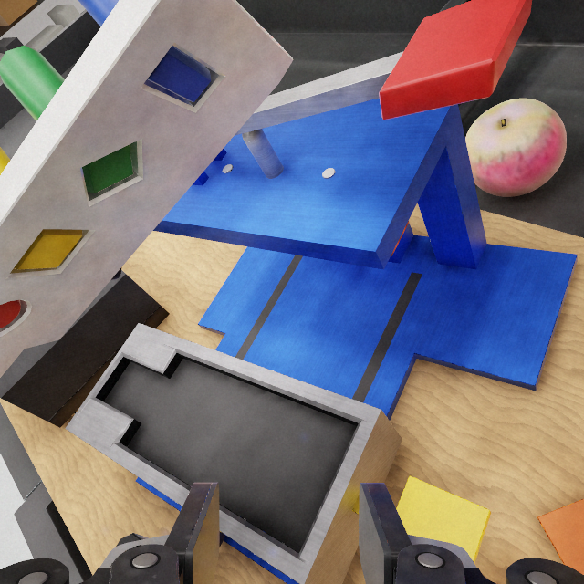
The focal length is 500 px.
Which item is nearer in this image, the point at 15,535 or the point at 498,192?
the point at 498,192

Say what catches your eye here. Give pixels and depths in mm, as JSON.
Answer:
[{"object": "pink yellow apple", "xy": [511, 132], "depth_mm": 410}, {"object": "blue stand", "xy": [368, 308], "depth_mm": 338}]

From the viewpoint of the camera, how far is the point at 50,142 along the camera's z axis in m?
0.113

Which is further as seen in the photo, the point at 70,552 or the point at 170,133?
the point at 70,552

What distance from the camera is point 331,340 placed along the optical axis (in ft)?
1.102

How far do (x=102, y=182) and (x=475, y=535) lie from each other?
192mm

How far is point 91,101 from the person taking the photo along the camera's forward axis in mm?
109

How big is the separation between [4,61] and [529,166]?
0.391 metres

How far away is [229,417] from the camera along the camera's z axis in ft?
0.969

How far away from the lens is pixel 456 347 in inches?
11.62

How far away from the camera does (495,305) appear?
0.300 meters

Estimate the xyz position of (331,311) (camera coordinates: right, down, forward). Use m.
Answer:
(0.028, 0.014, 0.350)

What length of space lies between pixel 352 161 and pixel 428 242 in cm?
12.4

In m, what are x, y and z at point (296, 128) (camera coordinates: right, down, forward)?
(0.002, -0.095, 0.289)

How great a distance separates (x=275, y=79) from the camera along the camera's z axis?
6.11 inches

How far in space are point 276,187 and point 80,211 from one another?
0.455ft

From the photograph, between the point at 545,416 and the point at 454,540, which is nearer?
the point at 454,540

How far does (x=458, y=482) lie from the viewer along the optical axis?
26.0 cm
